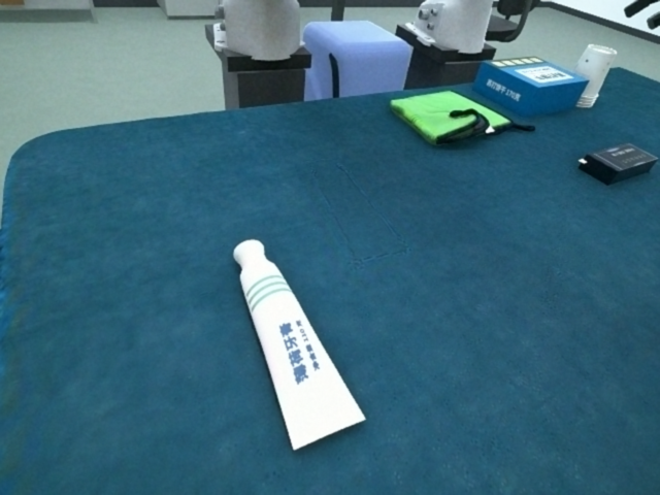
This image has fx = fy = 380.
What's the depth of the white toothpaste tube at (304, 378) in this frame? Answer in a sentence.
It's roughly 0.281 m from the lens.
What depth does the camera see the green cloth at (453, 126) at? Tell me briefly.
0.591 m.
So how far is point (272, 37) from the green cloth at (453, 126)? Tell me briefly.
~0.384 m
